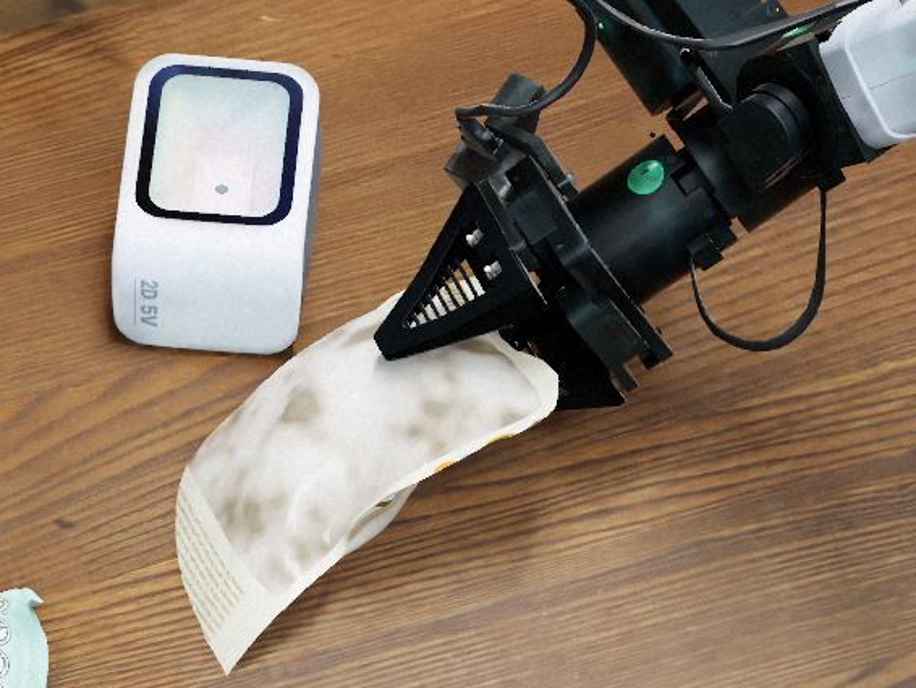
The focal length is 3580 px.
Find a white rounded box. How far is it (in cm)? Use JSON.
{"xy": [245, 148], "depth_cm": 172.0}
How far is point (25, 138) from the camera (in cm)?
179.7
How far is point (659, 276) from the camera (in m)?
1.562
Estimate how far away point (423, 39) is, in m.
1.860
